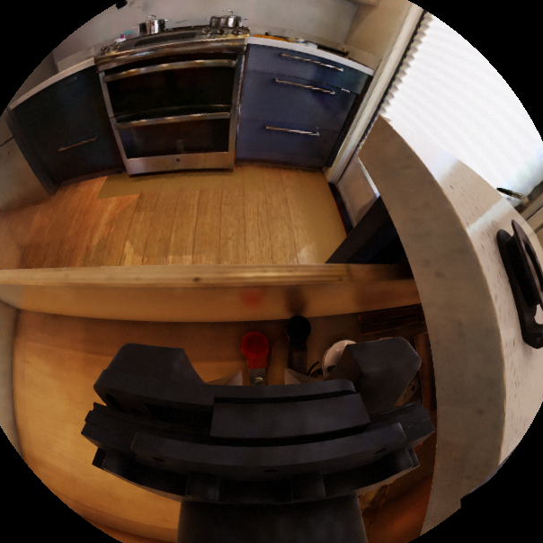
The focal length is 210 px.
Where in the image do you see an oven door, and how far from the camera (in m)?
(164, 81), 0.625 m

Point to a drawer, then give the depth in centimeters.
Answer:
(264,89), 82.9 centimeters

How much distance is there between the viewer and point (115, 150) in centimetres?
93.7

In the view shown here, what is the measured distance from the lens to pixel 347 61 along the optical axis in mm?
657

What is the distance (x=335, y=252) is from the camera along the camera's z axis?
194 mm

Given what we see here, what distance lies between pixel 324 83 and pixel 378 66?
349 millimetres

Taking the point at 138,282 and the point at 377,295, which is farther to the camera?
the point at 377,295

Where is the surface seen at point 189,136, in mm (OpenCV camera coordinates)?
(-462, -771, 968)

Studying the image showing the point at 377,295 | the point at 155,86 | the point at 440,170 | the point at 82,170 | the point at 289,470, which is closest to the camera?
the point at 289,470

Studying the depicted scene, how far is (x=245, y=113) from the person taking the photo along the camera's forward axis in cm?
95.8

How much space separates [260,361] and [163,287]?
3.86 inches

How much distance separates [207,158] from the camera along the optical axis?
1144mm

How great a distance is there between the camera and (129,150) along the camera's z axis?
92.8 centimetres

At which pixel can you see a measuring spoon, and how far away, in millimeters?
[250,348], 168 millimeters

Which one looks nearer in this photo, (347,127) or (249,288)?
(249,288)

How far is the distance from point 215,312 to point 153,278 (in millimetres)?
61

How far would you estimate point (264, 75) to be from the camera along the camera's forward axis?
74.8 centimetres

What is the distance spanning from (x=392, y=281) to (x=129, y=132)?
4.513ft

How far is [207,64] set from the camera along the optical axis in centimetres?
58.0

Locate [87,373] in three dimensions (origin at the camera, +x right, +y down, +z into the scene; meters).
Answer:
(-0.168, 0.094, 0.125)
